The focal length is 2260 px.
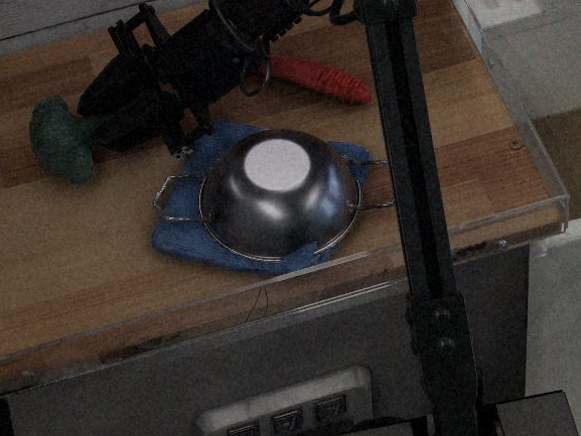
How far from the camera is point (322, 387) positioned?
1.41 m

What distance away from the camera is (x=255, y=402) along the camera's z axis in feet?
4.59

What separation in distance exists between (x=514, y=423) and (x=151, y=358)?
1.127ft

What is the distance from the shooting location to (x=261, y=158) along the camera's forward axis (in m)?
1.32

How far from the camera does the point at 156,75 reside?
1.34 metres

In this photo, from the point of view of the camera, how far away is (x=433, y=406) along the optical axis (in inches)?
41.02

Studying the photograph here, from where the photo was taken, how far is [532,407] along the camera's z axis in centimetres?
105.7

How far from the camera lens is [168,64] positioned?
1.34 m

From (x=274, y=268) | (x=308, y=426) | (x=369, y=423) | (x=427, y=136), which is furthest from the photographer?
(x=308, y=426)

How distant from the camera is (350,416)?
1.43 meters

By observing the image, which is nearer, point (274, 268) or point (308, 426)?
point (274, 268)

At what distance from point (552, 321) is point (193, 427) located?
250 mm

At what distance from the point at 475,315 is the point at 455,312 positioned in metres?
0.38

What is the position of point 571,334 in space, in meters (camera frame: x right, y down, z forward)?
(0.185, 0.077, 1.494)

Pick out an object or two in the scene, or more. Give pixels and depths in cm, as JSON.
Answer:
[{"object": "green toy vegetable", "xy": [66, 136], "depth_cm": 133.1}, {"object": "silver metal pan", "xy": [252, 199], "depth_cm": 130.2}, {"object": "spoon", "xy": [353, 90], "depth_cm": 138.4}]

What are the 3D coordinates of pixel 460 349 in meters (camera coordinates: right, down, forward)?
(0.078, 0.060, 1.038)

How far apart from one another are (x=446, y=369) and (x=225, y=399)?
375mm
